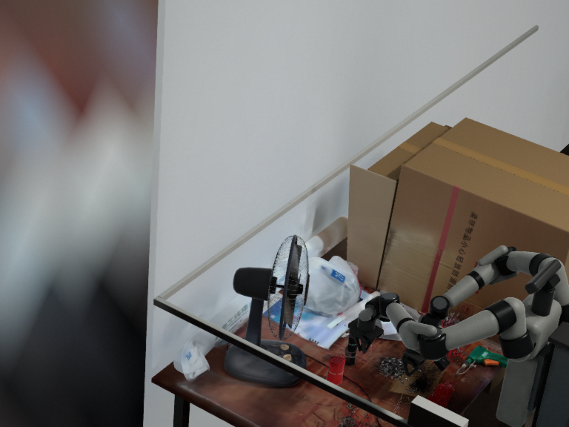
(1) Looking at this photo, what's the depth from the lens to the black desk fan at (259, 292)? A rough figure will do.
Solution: Maybe 4.3 m.
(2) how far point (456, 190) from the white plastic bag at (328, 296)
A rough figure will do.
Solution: About 0.6 m.
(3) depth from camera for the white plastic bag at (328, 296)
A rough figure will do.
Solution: It's roughly 4.8 m from the lens.
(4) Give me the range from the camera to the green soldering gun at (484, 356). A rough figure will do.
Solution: Roughly 4.7 m.
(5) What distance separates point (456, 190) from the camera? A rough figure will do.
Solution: Approximately 4.7 m.
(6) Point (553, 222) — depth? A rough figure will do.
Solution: I'd estimate 4.5 m.
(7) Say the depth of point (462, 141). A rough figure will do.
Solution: It's roughly 5.0 m from the lens.
